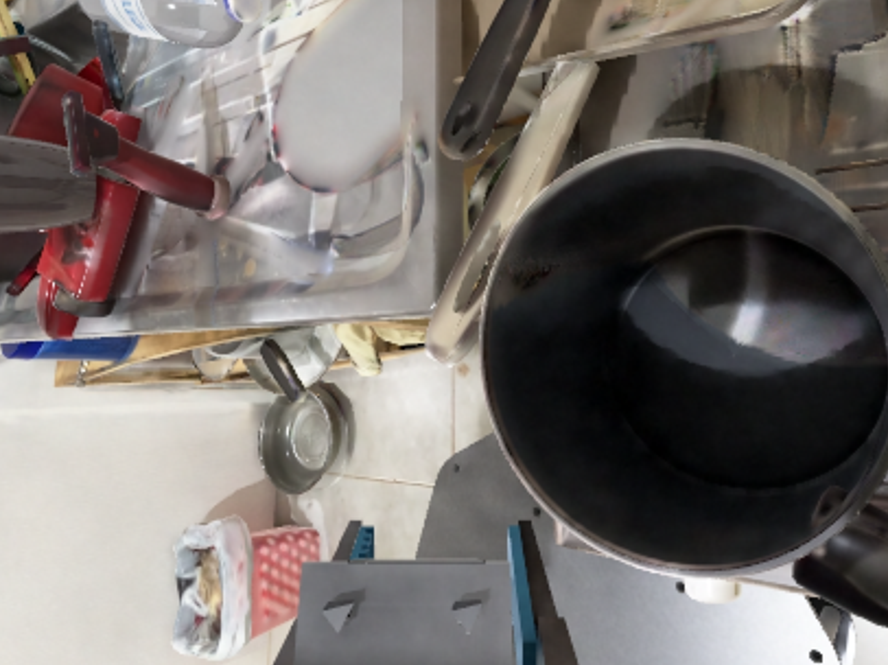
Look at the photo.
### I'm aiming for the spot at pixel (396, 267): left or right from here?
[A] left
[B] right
A

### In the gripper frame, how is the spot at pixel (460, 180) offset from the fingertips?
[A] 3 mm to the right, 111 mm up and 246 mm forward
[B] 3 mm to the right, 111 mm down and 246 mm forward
A

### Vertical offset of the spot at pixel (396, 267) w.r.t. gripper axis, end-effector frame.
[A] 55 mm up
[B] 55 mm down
A

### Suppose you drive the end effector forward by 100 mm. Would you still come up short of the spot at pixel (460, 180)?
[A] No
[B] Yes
B

